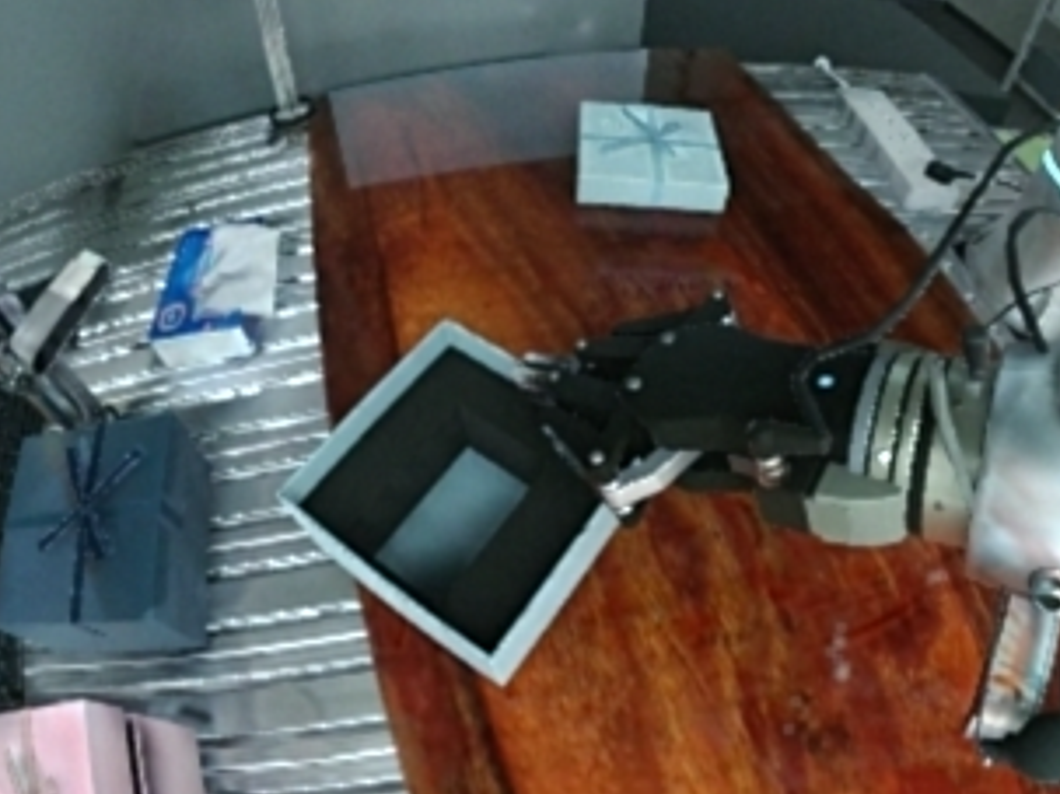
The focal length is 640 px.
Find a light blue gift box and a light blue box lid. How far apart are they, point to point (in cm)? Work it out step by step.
Light blue gift box: pixel (477, 522), depth ≈ 38.1 cm
Light blue box lid: pixel (610, 166), depth ≈ 61.1 cm
Difference across the image ≈ 32.2 cm
Depth difference = 61.1 - 38.1 = 23.0 cm
Total distance = √(difference across the image² + depth difference²) = √(32.2² + 23.0²) = 39.6 cm
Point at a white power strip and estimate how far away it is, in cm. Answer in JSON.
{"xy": [904, 155], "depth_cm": 68.7}
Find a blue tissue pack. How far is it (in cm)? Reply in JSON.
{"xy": [243, 257], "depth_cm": 48.8}
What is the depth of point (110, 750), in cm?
24.3
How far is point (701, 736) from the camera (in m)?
0.36
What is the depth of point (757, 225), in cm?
62.6
